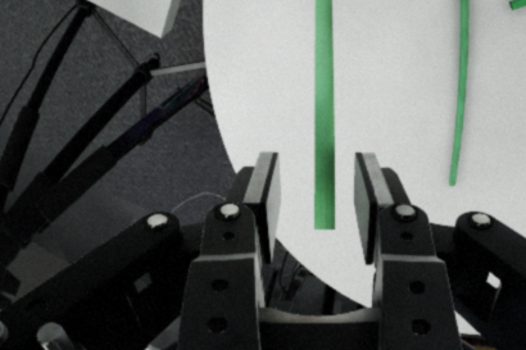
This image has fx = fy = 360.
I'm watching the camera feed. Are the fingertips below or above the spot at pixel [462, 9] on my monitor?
below

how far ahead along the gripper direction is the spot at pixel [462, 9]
16.2 centimetres

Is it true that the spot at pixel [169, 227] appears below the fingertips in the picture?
yes

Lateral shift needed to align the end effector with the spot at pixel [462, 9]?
right 11.9 centimetres

